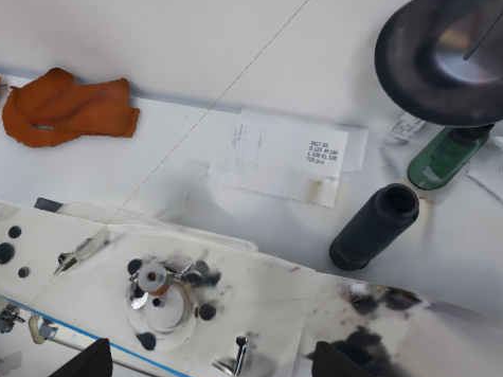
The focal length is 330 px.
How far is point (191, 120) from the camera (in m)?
0.527
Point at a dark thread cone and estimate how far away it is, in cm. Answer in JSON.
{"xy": [394, 202], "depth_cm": 26.2}
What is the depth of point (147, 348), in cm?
22.0
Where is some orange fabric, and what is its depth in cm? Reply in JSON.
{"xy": [111, 97], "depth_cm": 54.1}
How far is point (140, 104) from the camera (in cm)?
55.1
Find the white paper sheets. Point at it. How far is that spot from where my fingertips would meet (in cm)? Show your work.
Where the fingertips would meet: at (212, 354), depth ≈ 10.8 cm
White paper sheets: at (291, 162), depth ≈ 47.9 cm
Forward = object depth - fingertip depth = 47.9 - 10.8 = 37.1 cm
Right of the fingertips ≈ 12.2 cm
Down from the fingertips ≈ -14.4 cm
Total distance = √(forward² + right² + down²) = √(37.1² + 12.2² + (-14.4)²) = 41.6 cm
